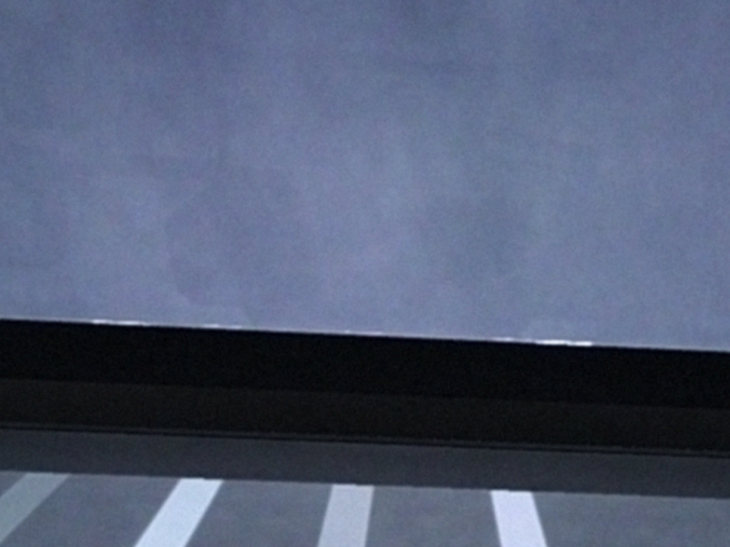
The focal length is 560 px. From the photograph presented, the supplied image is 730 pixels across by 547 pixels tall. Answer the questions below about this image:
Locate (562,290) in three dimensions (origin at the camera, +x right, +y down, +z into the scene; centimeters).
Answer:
(4.2, 0.4, 11.4)

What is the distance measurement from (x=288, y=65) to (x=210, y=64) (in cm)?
1.5

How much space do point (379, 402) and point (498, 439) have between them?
0.04 m

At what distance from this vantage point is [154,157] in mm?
118

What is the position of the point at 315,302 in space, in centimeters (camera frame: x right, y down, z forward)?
(-1.0, 0.6, 12.2)

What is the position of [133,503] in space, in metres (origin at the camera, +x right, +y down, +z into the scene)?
(-0.054, 0.055, 0.140)

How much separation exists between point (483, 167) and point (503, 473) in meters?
0.07

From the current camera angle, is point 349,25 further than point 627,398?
No

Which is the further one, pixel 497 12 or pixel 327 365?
pixel 327 365

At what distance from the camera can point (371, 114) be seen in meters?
0.11

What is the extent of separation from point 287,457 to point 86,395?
72mm

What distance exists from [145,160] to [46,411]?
91mm

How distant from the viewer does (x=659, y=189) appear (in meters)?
0.11

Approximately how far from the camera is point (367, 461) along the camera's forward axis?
0.14 metres

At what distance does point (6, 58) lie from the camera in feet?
0.38

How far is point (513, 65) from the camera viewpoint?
105 mm

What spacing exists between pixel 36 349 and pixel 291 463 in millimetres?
96

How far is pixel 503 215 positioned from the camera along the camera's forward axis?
0.368 ft

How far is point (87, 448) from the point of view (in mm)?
149

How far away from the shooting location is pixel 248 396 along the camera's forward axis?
0.574 feet

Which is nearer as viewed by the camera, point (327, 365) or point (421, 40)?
point (421, 40)

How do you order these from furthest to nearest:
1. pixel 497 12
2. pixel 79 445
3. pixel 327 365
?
pixel 327 365 > pixel 79 445 > pixel 497 12

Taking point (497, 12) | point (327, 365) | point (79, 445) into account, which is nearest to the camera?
point (497, 12)
